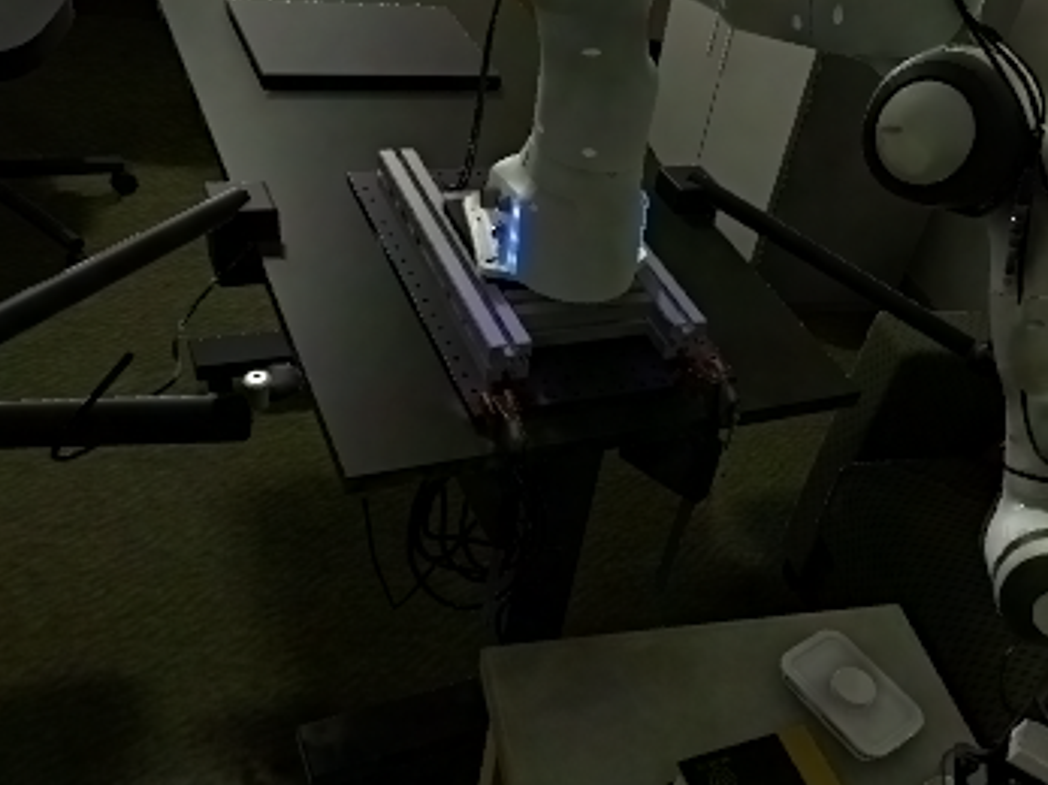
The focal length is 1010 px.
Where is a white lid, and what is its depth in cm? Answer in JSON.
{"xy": [835, 665], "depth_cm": 119.7}
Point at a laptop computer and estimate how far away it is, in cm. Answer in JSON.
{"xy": [288, 52], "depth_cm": 139.8}
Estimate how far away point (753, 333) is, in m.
1.192
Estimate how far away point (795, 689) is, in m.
1.178
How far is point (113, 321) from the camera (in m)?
2.100
